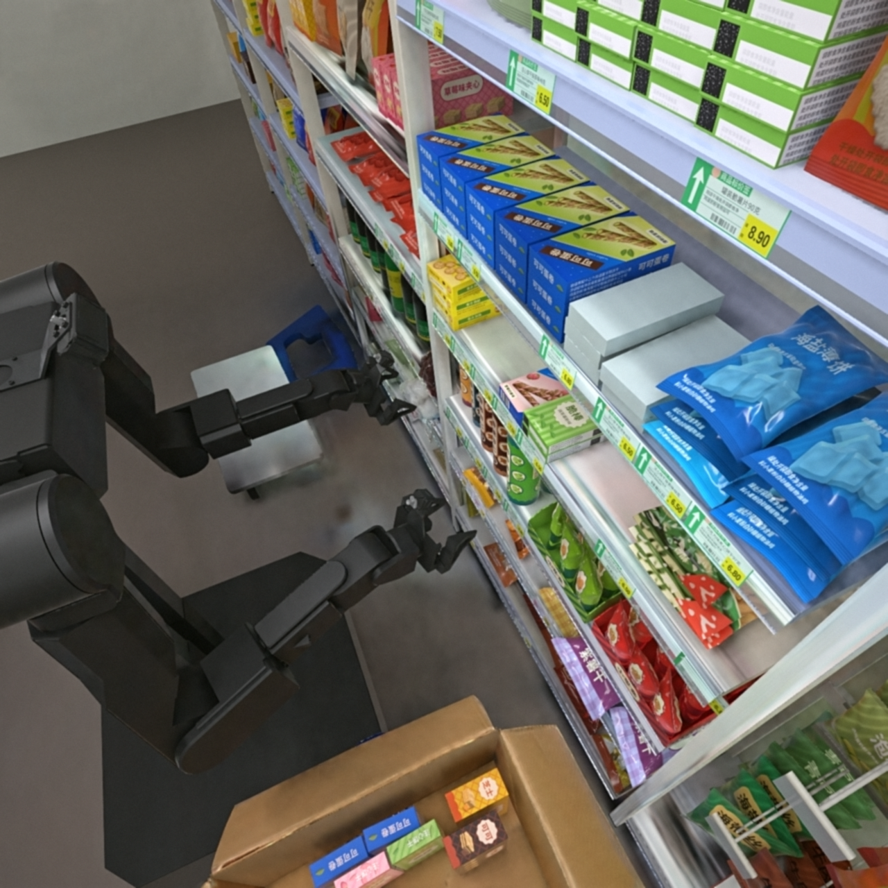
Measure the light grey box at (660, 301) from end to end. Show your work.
True size ≈ 16.1 cm
Edge pixels: (580, 332), (710, 283)
Size in the image = √((710 − 580)² + (332 − 283)²) = 139 px
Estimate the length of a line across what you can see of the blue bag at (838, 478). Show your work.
True size ≈ 10.2 cm
Edge pixels: (815, 428), (869, 543)
Size in the image = √((869 − 815)² + (543 − 428)²) = 127 px
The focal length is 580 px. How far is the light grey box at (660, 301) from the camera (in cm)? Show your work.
Depth = focal length × true size / size in the image = 580 × 16.1 / 139 = 67.2 cm
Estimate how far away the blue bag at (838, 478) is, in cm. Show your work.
Depth = focal length × true size / size in the image = 580 × 10.2 / 127 = 46.6 cm
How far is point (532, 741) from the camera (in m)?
0.93
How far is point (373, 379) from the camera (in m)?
1.19
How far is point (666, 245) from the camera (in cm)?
68.0
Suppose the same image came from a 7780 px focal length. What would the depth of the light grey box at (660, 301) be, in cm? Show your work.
Depth = focal length × true size / size in the image = 7780 × 16.1 / 139 = 901.1 cm
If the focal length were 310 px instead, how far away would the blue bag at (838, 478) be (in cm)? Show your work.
Depth = focal length × true size / size in the image = 310 × 10.2 / 127 = 24.9 cm
